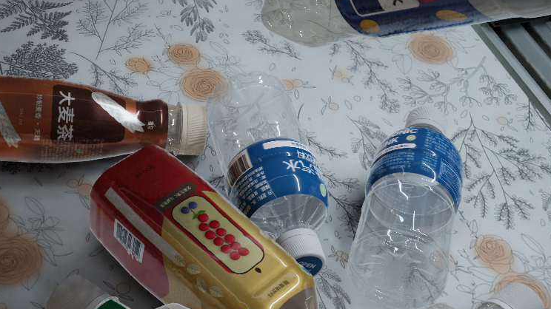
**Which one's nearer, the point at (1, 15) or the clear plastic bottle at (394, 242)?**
the clear plastic bottle at (394, 242)

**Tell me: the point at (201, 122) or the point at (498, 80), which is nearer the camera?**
the point at (201, 122)

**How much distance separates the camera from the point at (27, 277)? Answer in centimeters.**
approx. 62.0 centimetres

